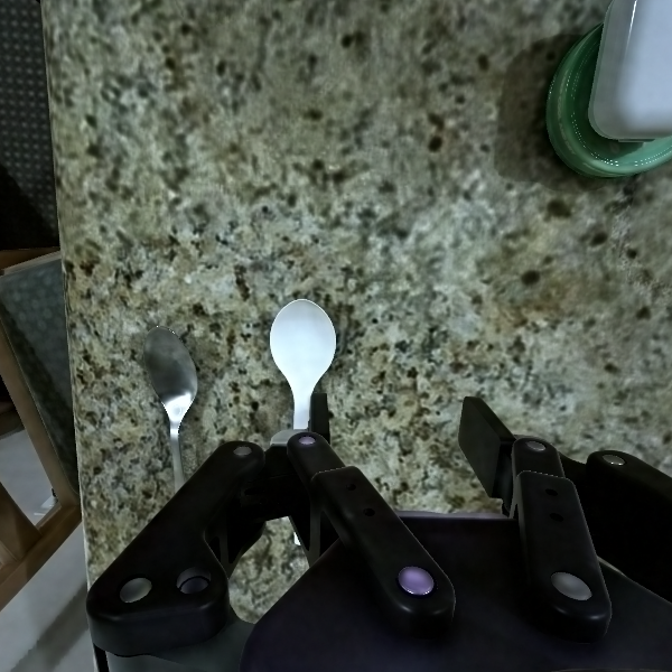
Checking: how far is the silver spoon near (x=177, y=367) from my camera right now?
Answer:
0.240 meters
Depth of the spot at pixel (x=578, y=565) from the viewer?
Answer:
0.074 meters
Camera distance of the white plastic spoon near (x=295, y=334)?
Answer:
0.233 meters
